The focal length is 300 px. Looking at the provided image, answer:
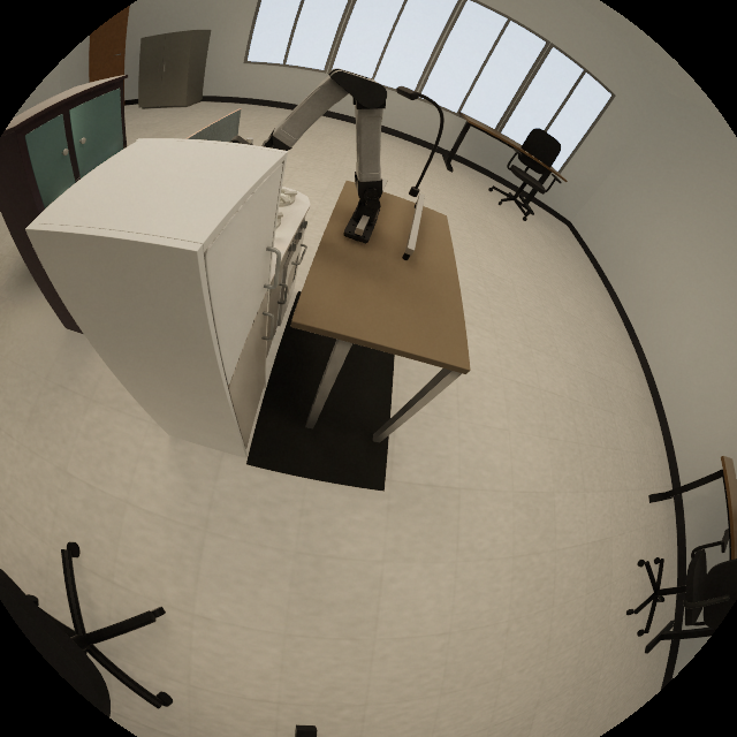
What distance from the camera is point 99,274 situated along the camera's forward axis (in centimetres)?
25.2

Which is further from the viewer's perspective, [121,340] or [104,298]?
[121,340]

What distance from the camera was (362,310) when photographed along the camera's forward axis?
0.62 meters

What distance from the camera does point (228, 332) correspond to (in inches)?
16.56

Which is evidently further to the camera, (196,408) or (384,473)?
(384,473)

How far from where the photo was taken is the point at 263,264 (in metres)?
0.52

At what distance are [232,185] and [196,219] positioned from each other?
0.08 metres

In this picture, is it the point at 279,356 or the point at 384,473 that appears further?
the point at 279,356

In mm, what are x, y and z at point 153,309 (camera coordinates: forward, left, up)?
(306, 271, 75)

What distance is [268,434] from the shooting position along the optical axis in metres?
1.01

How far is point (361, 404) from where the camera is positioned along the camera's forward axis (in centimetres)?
118.2

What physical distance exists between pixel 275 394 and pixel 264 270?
2.096ft

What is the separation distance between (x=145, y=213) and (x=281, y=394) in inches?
35.75

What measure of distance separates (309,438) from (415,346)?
0.61 m

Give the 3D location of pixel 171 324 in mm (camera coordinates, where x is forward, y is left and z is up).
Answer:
(330, 258, 58)

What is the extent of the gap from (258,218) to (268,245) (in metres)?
0.13

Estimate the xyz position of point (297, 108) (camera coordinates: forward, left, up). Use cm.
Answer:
(45.2, 14.9, 54.7)

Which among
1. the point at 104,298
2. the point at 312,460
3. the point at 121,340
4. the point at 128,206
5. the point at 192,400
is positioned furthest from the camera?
the point at 312,460

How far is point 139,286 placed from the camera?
0.27 m

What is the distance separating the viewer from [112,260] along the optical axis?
0.771ft

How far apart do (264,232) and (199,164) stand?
0.537 ft

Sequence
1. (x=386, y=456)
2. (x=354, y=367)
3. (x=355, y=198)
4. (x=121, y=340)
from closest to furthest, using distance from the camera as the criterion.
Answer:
(x=121, y=340) → (x=355, y=198) → (x=386, y=456) → (x=354, y=367)

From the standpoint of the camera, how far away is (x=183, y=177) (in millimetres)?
283
